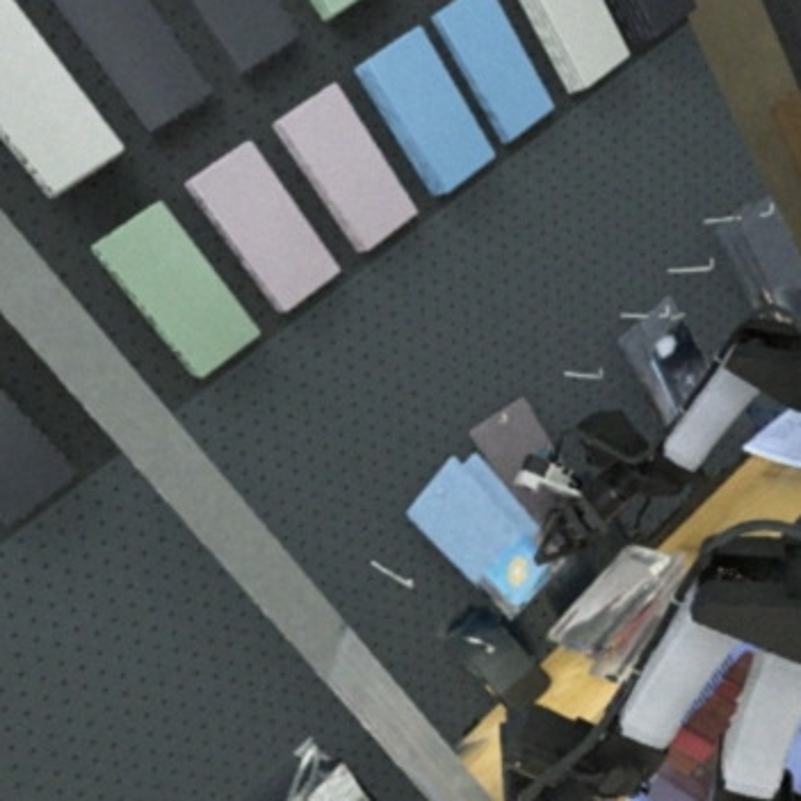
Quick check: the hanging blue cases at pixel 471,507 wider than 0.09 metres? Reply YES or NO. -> YES
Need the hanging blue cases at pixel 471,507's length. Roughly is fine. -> 0.2 metres
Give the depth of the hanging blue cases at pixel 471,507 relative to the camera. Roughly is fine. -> 1.3 metres
